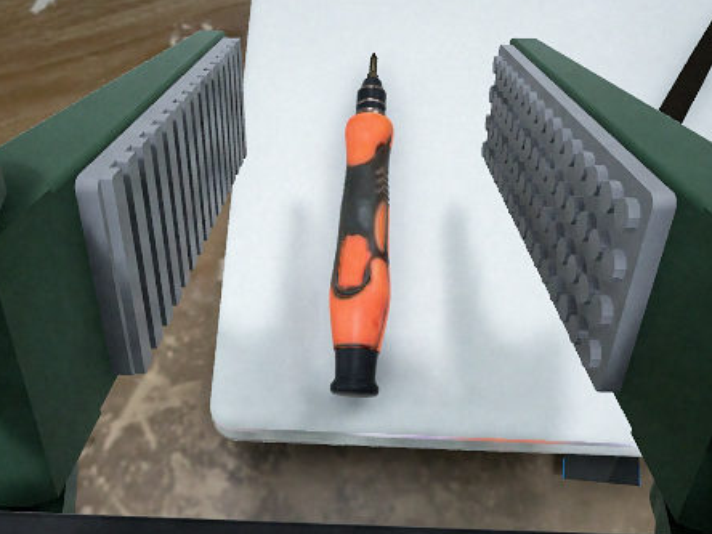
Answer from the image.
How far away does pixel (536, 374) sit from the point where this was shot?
21.1 centimetres
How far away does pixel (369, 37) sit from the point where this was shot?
25.0 centimetres
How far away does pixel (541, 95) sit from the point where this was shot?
8.5 centimetres
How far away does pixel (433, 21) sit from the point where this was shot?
25.3 centimetres
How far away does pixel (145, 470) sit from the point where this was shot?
22.8 centimetres
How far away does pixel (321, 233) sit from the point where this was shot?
22.5 centimetres
